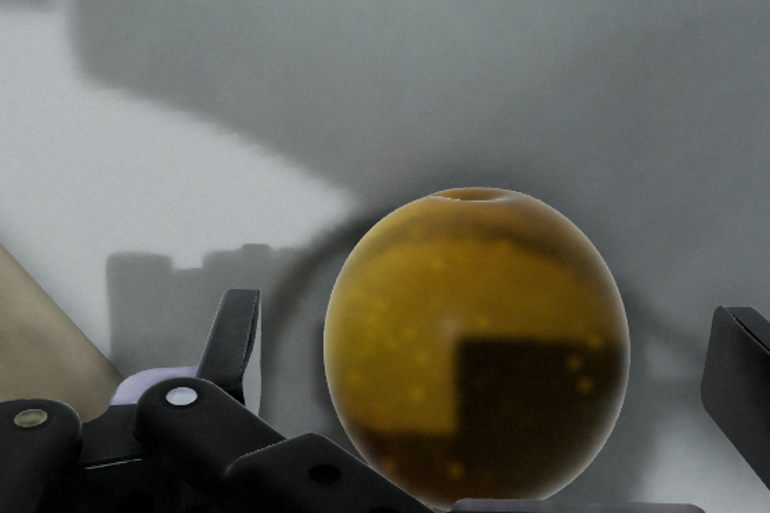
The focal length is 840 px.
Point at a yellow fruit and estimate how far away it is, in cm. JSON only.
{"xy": [477, 286], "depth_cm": 13.7}
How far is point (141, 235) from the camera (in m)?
0.186
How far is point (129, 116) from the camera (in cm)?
17.8
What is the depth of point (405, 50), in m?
0.175
